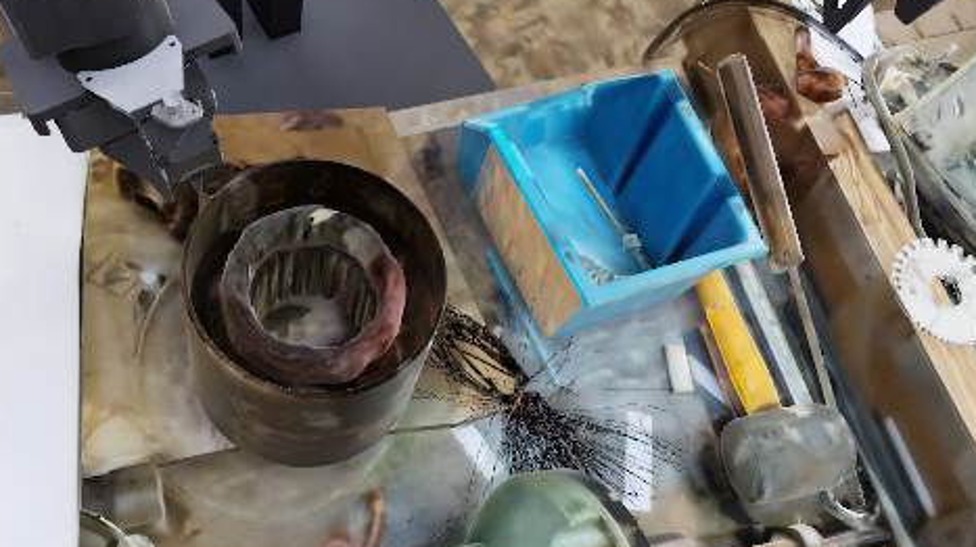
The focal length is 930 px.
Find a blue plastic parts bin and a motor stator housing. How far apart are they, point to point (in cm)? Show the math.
Blue plastic parts bin: at (638, 117), depth ≈ 70.2 cm
Motor stator housing: at (239, 220), depth ≈ 58.0 cm
Gap across the image ≈ 28.7 cm
Depth gap = 70.2 - 58.0 = 12.2 cm
Distance = √(gap across the image² + depth gap²) = √(28.7² + 12.2²) = 31.2 cm
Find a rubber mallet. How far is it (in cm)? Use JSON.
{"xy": [797, 452], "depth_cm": 62.5}
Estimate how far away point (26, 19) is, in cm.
38.3
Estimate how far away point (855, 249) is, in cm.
67.2
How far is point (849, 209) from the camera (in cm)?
67.0
